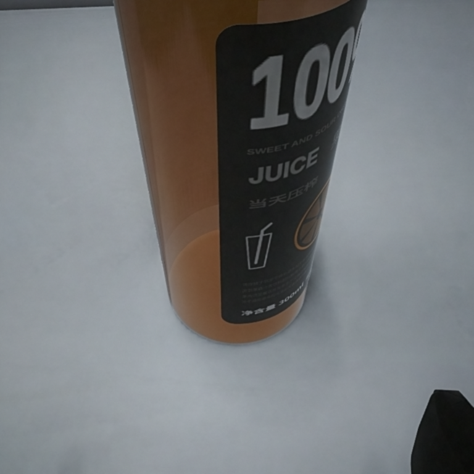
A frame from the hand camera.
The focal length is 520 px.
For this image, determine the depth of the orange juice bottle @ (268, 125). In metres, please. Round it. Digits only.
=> 0.11
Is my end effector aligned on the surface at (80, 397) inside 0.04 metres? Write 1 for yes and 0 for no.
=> 0
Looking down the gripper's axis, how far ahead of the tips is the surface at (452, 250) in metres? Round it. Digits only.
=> 0.11
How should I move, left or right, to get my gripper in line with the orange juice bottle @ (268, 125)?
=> right
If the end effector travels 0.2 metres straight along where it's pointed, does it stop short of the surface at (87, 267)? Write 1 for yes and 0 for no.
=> 0
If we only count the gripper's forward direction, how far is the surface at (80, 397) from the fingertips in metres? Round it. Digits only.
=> 0.05
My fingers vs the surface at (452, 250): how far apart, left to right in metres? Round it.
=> right: 0.10
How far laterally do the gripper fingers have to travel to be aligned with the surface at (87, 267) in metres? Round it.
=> left: 0.05
